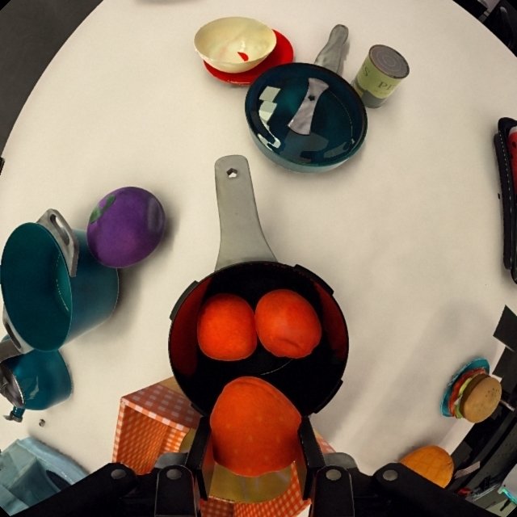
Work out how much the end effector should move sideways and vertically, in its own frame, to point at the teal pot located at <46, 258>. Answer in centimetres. 24.0cm to the left and 8.8cm up
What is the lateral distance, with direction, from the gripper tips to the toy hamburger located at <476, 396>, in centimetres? 26.7cm to the right
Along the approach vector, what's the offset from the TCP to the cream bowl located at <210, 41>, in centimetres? Roughly 7.9cm
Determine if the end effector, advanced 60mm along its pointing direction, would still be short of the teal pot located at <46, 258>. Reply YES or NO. YES
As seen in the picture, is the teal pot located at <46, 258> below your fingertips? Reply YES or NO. NO
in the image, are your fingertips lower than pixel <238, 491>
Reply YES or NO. NO
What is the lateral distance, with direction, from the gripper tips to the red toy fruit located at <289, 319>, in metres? 0.023m to the right
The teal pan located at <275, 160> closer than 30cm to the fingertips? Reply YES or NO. YES
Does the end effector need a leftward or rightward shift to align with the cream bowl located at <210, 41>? Left
